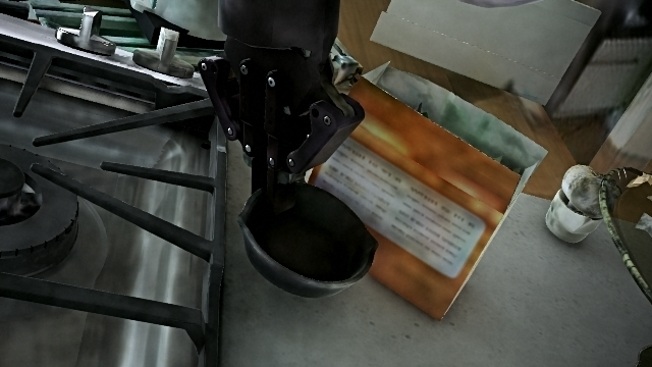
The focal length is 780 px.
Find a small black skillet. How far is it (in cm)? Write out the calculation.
Pixel: (325, 232)
Edge pixels: (255, 191), (350, 286)
Size in the image = sqrt((350 - 255)**2 + (286 - 191)**2) = 134 px
Actual size ~ 9.3 cm
Distance = focal length * actual size / size in the image = 780 * 9.3 / 134 = 54.1 cm
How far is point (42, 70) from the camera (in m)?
0.577
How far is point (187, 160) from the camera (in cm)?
62.1
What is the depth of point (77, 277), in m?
0.524
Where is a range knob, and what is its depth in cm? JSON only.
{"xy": [90, 25], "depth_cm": 65.5}
